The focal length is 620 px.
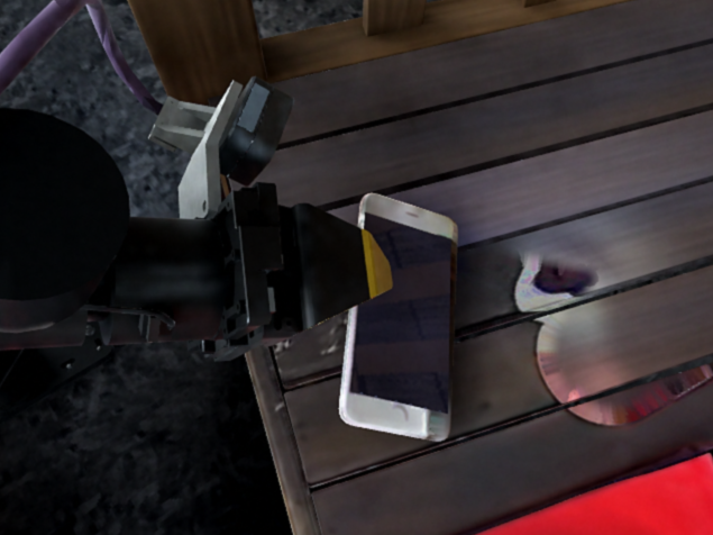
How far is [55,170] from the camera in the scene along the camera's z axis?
0.184 metres

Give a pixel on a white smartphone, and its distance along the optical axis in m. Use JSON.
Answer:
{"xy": [408, 386], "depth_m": 0.327}

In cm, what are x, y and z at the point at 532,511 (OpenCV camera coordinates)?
(9.4, 13.0, 33.0)

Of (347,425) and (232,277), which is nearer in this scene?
(232,277)

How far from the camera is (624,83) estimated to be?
0.436m

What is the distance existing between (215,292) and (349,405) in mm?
90

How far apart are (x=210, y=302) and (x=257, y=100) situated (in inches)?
4.03

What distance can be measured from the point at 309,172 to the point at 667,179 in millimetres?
237

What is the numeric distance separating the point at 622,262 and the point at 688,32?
20.1cm

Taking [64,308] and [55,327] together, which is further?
[55,327]

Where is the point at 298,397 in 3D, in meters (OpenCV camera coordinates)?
(-0.033, 0.073, 0.352)

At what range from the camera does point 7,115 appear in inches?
7.14

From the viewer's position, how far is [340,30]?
17.77 inches

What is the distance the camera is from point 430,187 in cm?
40.3

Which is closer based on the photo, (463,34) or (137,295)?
(137,295)

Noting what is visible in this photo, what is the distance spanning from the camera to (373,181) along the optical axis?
0.405 meters

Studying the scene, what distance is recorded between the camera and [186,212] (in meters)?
0.315

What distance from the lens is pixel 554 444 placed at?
0.343 metres
